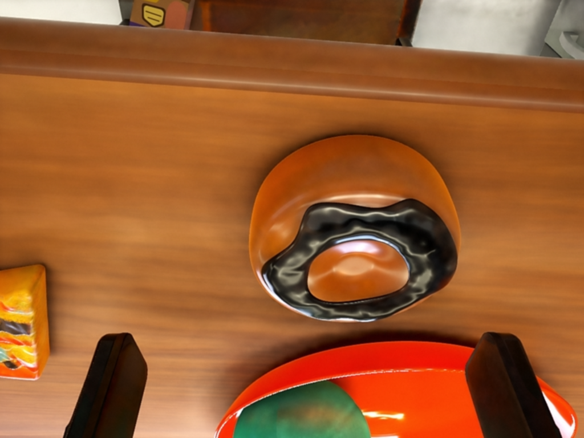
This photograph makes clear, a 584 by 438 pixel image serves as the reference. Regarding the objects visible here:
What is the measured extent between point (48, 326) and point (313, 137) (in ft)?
0.485

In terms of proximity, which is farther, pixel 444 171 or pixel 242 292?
pixel 242 292

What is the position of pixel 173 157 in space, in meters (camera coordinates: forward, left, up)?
(0.122, 0.034, 0.018)

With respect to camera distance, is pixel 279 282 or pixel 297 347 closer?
pixel 279 282

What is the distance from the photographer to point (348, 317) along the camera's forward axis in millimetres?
128

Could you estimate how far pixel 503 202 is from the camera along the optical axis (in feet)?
0.434

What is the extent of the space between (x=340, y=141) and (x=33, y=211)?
101mm

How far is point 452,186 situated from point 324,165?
0.154ft

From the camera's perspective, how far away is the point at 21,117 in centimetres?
11.3

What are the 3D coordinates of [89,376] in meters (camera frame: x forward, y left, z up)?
(0.092, 0.044, -0.034)

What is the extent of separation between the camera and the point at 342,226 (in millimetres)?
102

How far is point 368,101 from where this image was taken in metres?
0.109

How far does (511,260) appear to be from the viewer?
15.1 centimetres

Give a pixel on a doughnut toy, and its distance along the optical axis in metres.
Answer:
[389,217], 0.100 metres

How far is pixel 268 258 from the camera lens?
0.113 metres

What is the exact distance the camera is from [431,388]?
213mm

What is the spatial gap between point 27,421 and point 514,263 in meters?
0.285

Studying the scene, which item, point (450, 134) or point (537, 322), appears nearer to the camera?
point (450, 134)
